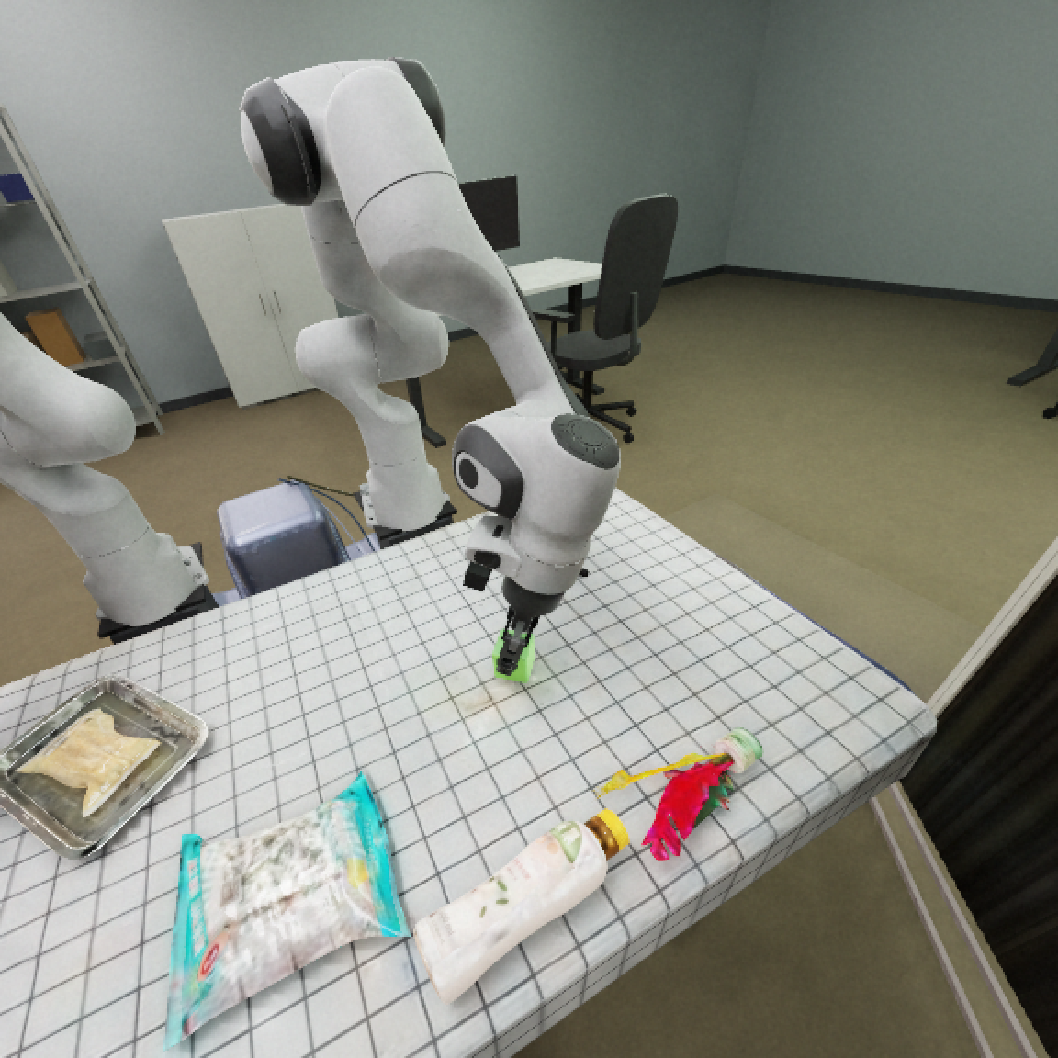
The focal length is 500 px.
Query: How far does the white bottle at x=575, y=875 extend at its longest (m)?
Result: 0.199
